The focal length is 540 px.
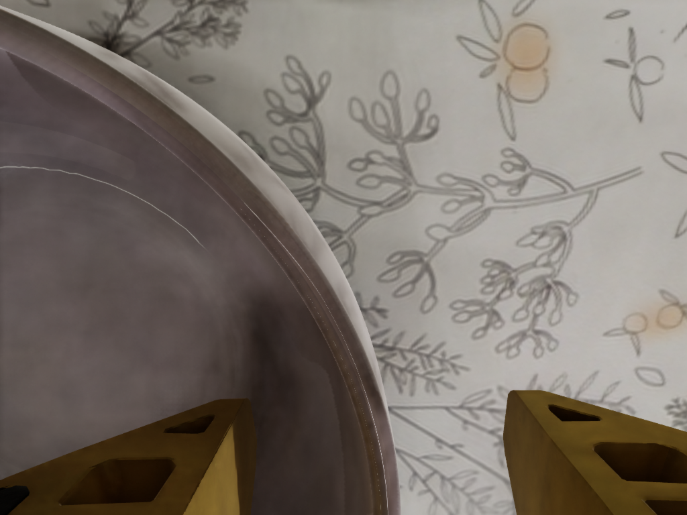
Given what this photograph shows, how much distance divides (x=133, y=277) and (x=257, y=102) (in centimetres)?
5.3

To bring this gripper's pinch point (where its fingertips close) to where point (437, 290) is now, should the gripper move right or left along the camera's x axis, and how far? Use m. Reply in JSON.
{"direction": "right", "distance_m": 0.019}

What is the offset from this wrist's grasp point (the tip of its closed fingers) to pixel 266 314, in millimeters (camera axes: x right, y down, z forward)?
(-24, -15, 33)

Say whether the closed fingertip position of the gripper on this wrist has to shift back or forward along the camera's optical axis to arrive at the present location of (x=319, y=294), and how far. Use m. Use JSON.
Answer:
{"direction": "back", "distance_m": 0.026}

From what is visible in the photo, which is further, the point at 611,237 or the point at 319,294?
the point at 611,237

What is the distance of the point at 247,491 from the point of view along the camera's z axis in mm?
89

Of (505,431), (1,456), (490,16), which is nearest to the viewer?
(505,431)

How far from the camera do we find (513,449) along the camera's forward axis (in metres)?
0.090

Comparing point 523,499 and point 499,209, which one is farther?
point 499,209

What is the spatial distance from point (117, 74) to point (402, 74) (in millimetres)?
80

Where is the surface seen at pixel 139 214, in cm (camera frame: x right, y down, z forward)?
(-4.8, -1.0, 12.6)

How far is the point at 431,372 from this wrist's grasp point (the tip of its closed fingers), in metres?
0.057

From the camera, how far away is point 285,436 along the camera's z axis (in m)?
0.132

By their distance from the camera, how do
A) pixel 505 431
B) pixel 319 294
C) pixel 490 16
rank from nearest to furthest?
pixel 319 294 < pixel 505 431 < pixel 490 16

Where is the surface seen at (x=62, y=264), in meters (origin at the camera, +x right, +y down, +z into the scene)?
(-0.069, 0.002, 0.132)

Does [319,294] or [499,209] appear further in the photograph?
[499,209]

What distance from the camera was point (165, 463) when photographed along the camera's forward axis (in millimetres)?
71

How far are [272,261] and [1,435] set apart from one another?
0.094 m

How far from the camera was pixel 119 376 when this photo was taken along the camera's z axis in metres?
0.140

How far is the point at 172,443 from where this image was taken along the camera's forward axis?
74 mm

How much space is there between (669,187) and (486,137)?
0.157ft

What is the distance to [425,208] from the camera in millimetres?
137

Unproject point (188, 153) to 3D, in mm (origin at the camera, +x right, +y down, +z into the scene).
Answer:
(-18, -12, 64)

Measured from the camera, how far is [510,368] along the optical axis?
0.487 feet

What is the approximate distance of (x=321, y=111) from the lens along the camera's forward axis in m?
0.131

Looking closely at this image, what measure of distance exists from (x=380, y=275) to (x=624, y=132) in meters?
0.069

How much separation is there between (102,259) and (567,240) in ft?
0.382
